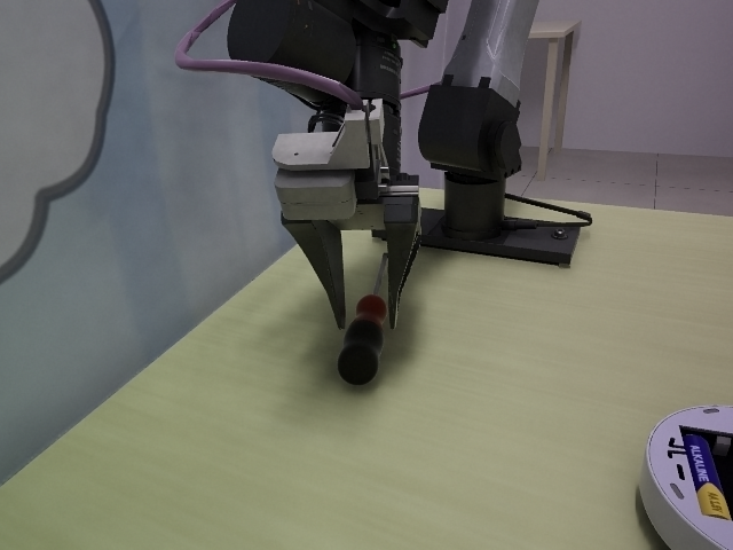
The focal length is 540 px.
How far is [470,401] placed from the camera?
360 mm

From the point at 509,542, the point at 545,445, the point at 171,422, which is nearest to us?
the point at 509,542

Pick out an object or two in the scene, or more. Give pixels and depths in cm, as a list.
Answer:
- red black flathead screwdriver (360, 369): 36.3 cm

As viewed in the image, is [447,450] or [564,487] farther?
[447,450]

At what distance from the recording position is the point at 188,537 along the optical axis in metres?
0.282

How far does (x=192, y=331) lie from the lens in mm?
457

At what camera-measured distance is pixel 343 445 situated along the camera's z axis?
1.091 feet

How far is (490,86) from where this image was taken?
473 millimetres

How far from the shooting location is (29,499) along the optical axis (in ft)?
1.019

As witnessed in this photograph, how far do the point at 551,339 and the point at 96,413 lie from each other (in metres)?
0.337

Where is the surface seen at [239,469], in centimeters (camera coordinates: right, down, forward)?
(-7.6, 11.7, 32.1)

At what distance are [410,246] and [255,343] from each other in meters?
0.160

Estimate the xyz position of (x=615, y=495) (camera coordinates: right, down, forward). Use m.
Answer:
(0.134, 0.118, 0.289)

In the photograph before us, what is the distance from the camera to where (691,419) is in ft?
0.937

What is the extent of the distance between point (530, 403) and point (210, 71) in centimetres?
27.9

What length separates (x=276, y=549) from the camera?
0.273 meters

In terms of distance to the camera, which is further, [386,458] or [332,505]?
[386,458]

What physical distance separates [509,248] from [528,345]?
0.145 metres
